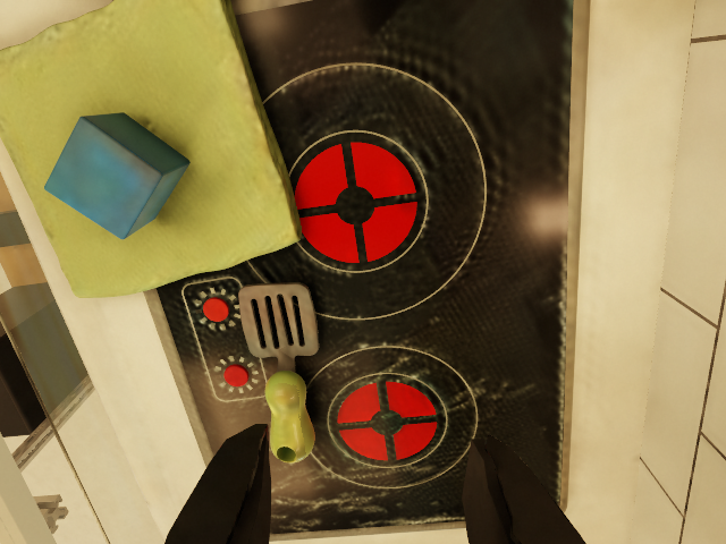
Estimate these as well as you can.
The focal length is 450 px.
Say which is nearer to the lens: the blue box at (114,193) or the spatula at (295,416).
The nearer one is the blue box.
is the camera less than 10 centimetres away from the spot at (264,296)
No.
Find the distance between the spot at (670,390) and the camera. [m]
Somewhere near 0.208 metres.
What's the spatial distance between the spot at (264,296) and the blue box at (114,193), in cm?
7.3 centimetres
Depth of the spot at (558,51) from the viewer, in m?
The spot at (558,51) sits about 0.166 metres away.
